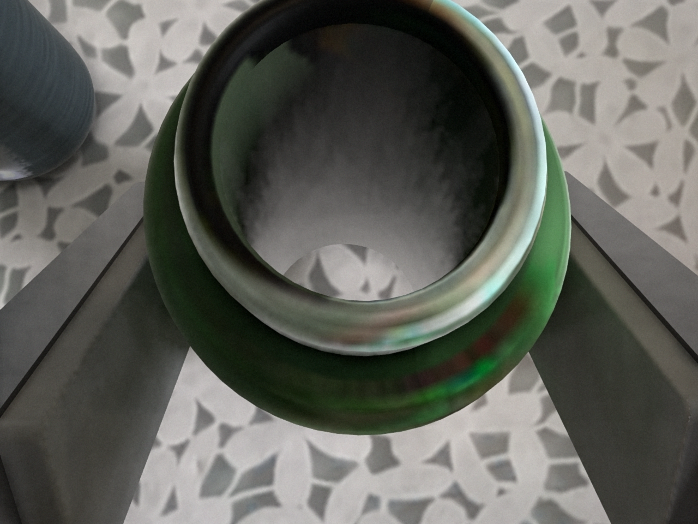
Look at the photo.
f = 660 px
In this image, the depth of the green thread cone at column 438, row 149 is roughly 61 mm.
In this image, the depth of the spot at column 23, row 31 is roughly 143 mm.
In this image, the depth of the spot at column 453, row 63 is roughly 45 mm.
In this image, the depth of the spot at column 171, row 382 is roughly 74 mm.
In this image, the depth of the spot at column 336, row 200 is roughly 106 mm.
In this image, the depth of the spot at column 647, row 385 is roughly 48 mm.
